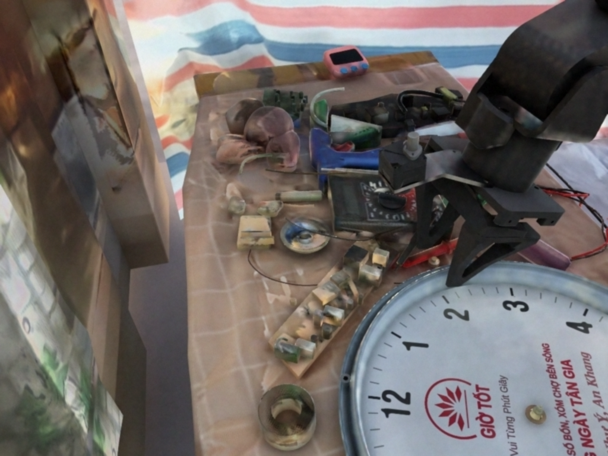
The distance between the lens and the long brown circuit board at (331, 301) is 46.1 centimetres.
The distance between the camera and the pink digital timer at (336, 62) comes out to 78.5 centimetres.
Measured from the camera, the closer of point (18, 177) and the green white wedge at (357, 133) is point (18, 177).
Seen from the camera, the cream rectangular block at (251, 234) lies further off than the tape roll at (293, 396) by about 14.4 centimetres.
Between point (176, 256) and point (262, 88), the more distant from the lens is point (176, 256).
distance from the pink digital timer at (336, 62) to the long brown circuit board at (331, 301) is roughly 46.2 centimetres
